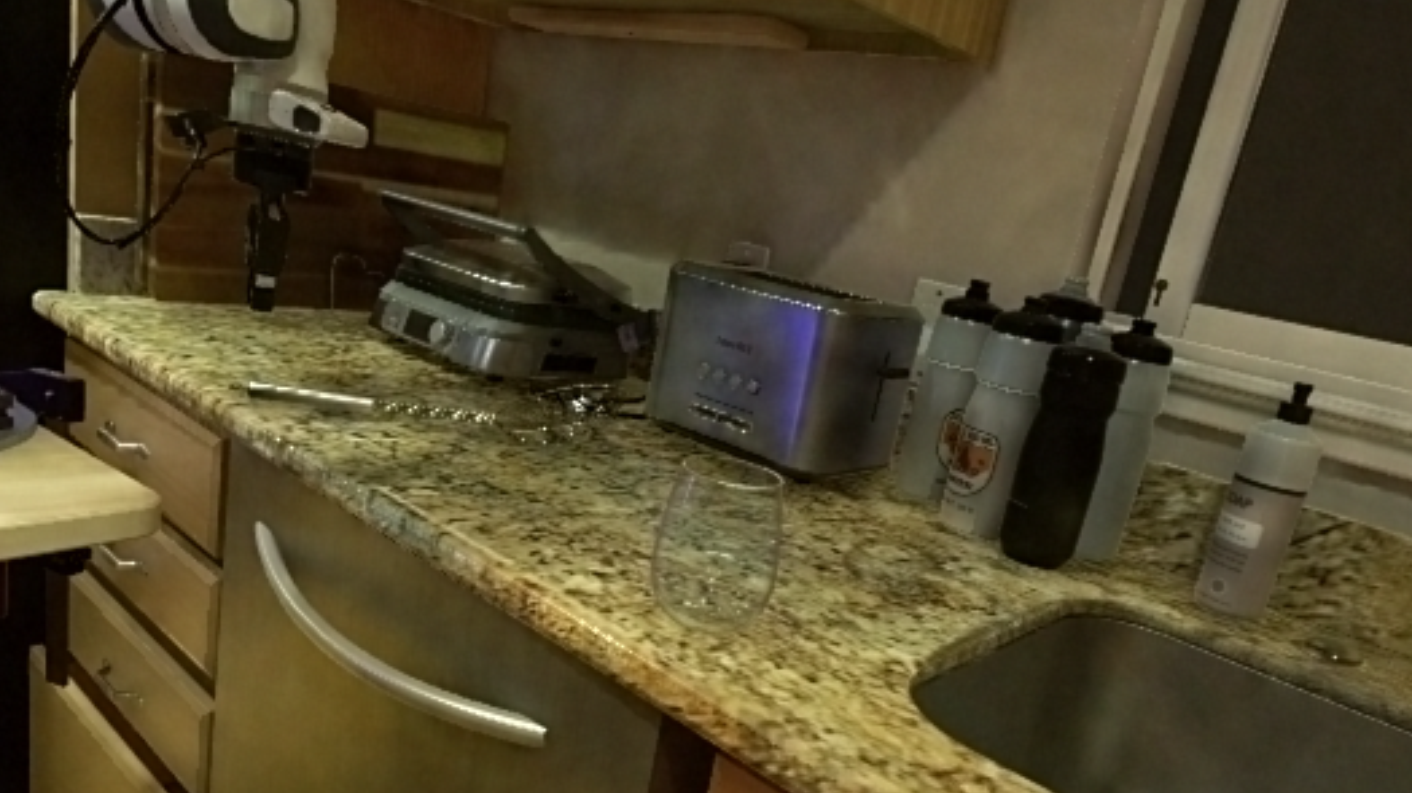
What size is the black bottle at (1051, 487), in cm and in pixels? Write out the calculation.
Real size ≈ 17.7 cm
Endpoints: (1029, 566), (1083, 379)
Size in the image = √((1083 − 1029)² + (566 − 379)²) = 195 px
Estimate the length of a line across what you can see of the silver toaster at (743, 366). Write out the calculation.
Real size ≈ 28.5 cm
Endpoints: (656, 345), (903, 405)
Size in the image = √((903 − 656)² + (405 − 345)²) = 254 px
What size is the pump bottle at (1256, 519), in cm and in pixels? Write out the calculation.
Real size ≈ 21.2 cm
Endpoints: (1222, 615), (1305, 384)
Size in the image = √((1305 − 1222)² + (615 − 384)²) = 245 px
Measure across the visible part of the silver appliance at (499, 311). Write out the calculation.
Real size ≈ 18.8 cm
Endpoints: (483, 373), (523, 223)
Size in the image = √((523 − 483)² + (373 − 223)²) = 155 px
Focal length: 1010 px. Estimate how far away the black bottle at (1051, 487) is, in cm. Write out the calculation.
Distance = focal length × real size ÷ size in the image = 1010 × 17.7 ÷ 195 = 91.7 cm
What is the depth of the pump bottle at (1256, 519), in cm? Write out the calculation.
Distance = focal length × real size ÷ size in the image = 1010 × 21.2 ÷ 245 = 87.4 cm
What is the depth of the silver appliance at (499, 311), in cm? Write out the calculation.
Distance = focal length × real size ÷ size in the image = 1010 × 18.8 ÷ 155 = 122.5 cm
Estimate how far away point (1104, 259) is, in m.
1.101
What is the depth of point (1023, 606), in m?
0.828
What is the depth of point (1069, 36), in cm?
105.4
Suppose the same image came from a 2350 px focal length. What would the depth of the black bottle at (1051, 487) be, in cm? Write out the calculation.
Distance = focal length × real size ÷ size in the image = 2350 × 17.7 ÷ 195 = 213.3 cm
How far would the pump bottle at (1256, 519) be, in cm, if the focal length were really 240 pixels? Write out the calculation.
Distance = focal length × real size ÷ size in the image = 240 × 21.2 ÷ 245 = 20.8 cm
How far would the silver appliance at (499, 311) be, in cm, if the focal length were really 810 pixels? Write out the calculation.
Distance = focal length × real size ÷ size in the image = 810 × 18.8 ÷ 155 = 98.2 cm
